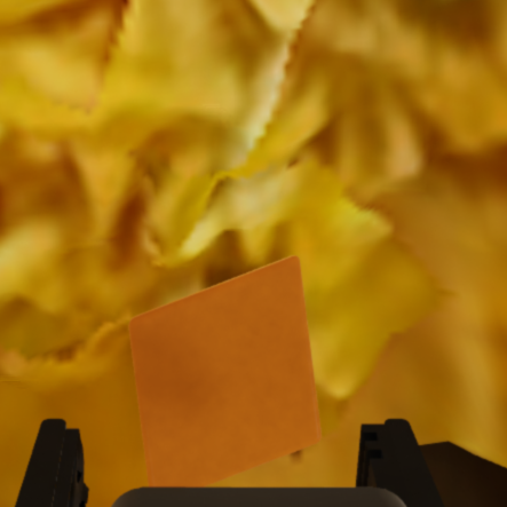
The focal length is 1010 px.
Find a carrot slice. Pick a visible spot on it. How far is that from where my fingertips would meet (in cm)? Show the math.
Where the fingertips would meet: at (224, 463), depth ≈ 15.6 cm
Carrot slice: at (195, 374), depth ≈ 18.1 cm
Ahead = object depth − fingertip depth = 18.1 − 15.6 = 2.5 cm
Right of the fingertips ≈ -0.4 cm
Down from the fingertips ≈ -1.0 cm
Total distance = √(ahead² + right² + down²) = √(2.5² + (-0.4)² + (-1.0)²) = 2.7 cm
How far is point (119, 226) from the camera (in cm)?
18.0
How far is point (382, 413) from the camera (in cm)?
18.6
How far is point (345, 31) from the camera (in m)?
0.17
